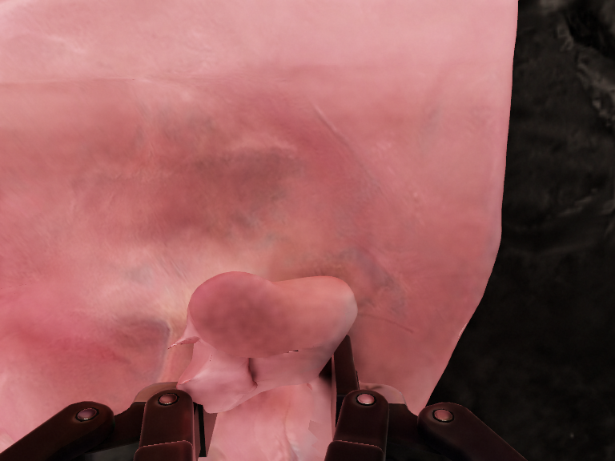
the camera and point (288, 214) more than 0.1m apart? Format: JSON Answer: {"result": true}
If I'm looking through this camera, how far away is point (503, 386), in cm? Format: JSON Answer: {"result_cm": 22.3}
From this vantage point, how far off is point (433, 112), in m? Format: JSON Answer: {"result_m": 0.172}
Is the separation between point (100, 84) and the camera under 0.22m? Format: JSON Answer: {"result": true}
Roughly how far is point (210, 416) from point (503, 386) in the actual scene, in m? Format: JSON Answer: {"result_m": 0.138}
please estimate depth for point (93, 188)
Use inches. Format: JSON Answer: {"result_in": 7.1}
